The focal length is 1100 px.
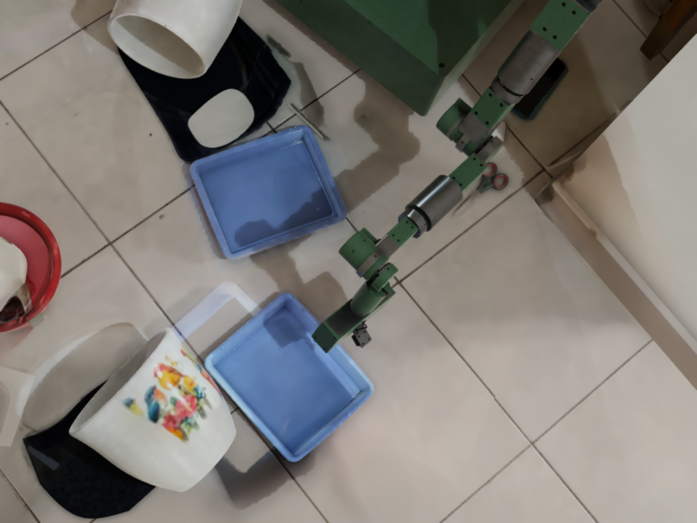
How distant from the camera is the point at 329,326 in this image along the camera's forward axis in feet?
6.316

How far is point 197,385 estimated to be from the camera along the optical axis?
6.183 ft

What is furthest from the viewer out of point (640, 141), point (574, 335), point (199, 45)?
point (574, 335)

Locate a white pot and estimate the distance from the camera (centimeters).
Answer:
(179, 438), 184.6 centimeters

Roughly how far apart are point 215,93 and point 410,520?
0.933 meters

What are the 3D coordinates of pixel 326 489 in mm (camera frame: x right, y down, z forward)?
(-42, 430, 2065)

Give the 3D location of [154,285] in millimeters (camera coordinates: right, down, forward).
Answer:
(-377, 47, 2123)

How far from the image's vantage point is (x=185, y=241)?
7.071 feet

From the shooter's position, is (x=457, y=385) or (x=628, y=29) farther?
(x=628, y=29)

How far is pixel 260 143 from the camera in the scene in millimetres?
2191

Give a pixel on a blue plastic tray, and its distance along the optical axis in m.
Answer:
(278, 368), 2.111 m

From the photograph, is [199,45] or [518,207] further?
[518,207]

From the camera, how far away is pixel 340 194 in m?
2.226

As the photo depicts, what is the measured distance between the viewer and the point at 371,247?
1.833 meters

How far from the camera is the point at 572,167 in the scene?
82.88 inches

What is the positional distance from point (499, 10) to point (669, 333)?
0.715 meters

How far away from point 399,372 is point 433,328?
4.50 inches

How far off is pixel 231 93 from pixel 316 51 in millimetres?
207

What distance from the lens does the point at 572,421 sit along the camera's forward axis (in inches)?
85.31
